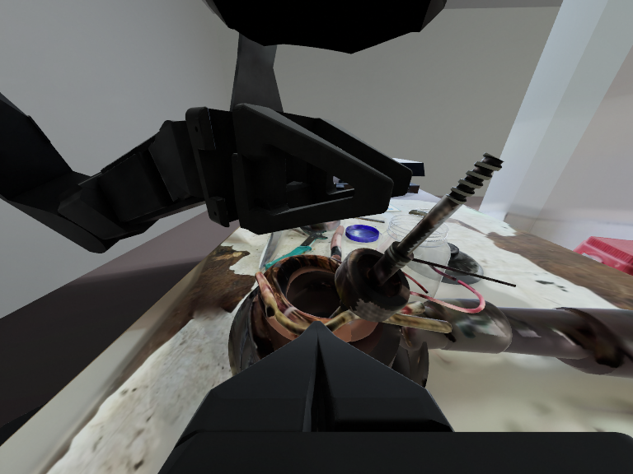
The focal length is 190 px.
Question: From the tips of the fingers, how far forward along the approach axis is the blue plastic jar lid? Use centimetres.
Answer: 34.0 cm

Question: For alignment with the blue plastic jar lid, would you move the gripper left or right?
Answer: right

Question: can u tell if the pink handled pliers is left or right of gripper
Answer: right

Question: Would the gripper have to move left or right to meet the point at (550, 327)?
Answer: right

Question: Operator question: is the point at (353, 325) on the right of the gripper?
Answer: yes

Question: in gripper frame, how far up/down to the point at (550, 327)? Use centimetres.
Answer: 1.9 cm down

